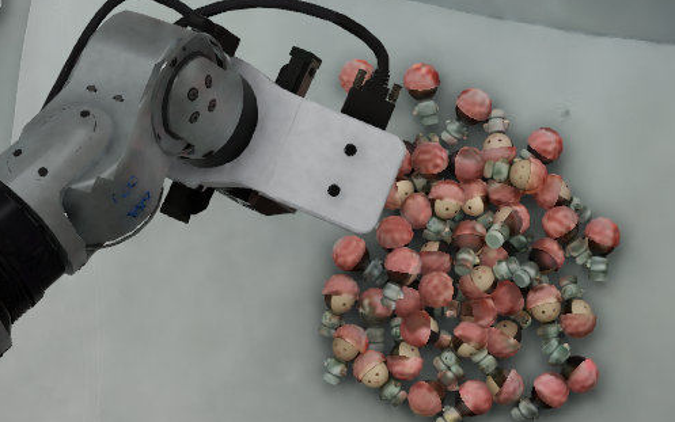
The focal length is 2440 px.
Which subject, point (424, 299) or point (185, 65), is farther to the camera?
point (424, 299)

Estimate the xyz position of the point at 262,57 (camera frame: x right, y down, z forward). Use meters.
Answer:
(-0.040, -0.082, 1.311)

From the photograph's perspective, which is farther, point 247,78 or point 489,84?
point 489,84

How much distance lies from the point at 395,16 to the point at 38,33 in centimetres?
19.3

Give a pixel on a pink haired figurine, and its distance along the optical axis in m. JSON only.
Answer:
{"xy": [356, 253], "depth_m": 1.276}

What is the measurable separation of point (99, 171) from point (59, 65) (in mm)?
290

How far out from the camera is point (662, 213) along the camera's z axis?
1291 millimetres

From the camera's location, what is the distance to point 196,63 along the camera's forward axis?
3.509 feet

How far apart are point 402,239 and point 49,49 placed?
219 millimetres

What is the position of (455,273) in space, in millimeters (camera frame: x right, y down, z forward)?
(63, 33, 1292)

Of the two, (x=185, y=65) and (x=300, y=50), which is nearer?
(x=185, y=65)

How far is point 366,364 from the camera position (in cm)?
127.1

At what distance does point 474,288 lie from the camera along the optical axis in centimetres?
126.7

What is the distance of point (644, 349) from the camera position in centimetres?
128.2

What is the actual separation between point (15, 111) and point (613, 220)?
0.325 meters

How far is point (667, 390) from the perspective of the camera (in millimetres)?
1279

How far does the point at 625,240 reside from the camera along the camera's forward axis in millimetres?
1290

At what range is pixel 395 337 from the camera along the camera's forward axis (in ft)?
4.194
